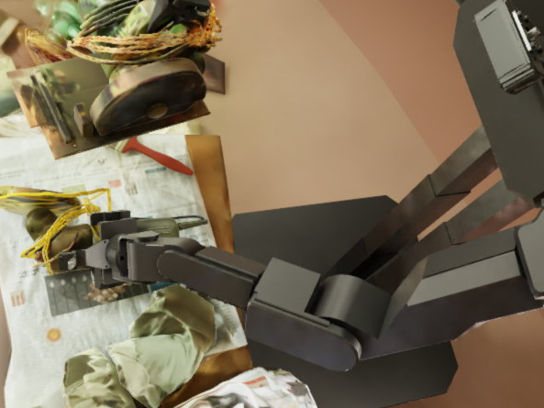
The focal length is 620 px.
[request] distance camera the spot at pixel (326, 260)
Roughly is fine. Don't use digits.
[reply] one hundred seventy-eight centimetres
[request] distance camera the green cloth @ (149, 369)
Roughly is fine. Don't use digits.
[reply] ninety-seven centimetres
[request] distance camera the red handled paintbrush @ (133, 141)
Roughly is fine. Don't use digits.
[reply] one hundred twenty-one centimetres
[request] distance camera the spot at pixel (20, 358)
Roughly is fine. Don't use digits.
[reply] one hundred two centimetres
